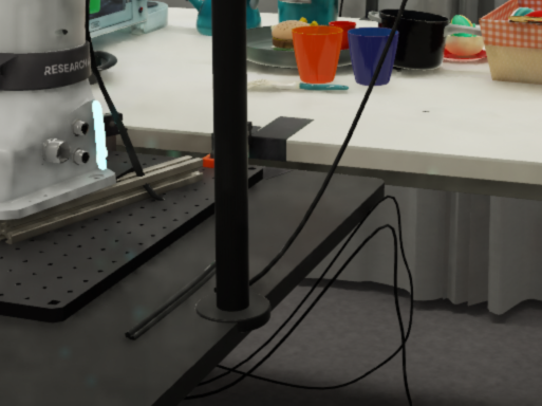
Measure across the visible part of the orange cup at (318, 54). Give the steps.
Actual size ≈ 6.6 cm
Opposite edges: (295, 54), (339, 54)
Size in pixels = 339 − 295 = 44 px
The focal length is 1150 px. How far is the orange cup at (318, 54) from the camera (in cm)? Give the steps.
Distance from the camera = focal length × actual size ÷ size in pixels = 1150 × 6.6 ÷ 44 = 172.5 cm
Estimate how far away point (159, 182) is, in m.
1.259
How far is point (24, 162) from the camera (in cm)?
110.8
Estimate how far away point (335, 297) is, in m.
2.891
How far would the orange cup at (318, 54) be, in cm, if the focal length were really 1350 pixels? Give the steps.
Distance from the camera = focal length × actual size ÷ size in pixels = 1350 × 6.6 ÷ 44 = 202.5 cm
